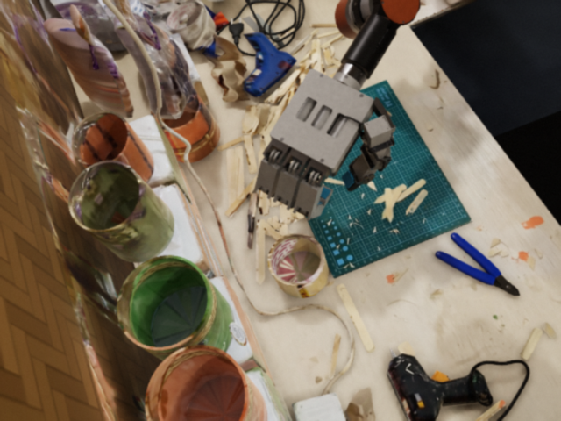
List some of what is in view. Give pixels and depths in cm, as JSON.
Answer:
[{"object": "blue glue gun", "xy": [260, 82], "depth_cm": 115.7}, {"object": "black glue gun", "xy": [414, 398], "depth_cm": 86.8}, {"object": "off-white power cable", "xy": [343, 372], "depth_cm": 91.8}]

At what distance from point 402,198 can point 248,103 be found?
33.8 centimetres

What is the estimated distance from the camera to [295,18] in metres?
1.235

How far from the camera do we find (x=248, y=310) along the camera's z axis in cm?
99.2

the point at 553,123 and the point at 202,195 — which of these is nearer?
the point at 202,195

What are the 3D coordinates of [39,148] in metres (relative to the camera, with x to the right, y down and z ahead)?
(-0.316, -0.081, 0.854)

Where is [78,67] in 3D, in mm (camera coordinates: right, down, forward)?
(-308, -217, 992)

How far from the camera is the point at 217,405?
0.746m

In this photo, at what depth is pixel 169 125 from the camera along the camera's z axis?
3.839ft

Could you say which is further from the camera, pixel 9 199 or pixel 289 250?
pixel 289 250

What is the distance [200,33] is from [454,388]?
0.759 m

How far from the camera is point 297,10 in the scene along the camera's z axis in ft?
4.103

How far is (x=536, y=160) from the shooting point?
55.98 inches

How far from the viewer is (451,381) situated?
869mm

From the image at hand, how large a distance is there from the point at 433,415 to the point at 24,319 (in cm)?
54.1

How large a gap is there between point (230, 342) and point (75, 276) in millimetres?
197

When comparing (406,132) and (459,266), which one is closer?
(459,266)

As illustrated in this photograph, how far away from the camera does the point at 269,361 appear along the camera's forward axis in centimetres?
95.1
